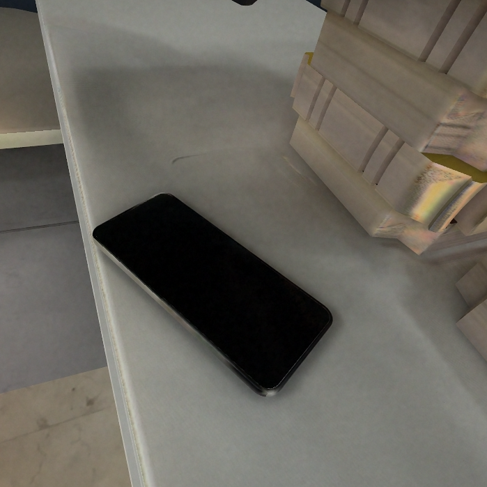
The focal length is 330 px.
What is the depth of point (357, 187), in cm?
28.9
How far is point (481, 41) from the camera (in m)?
0.182
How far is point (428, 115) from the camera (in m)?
0.219
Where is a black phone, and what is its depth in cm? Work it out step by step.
Position in the image: (228, 301)
Opposite edges: (118, 214), (304, 360)
Apparent size = √((304 - 118)² + (360 - 214)²) = 236 px
Real size ≈ 16.9 cm
Depth = focal length × real size / apparent size = 330 × 16.9 / 236 = 23.6 cm
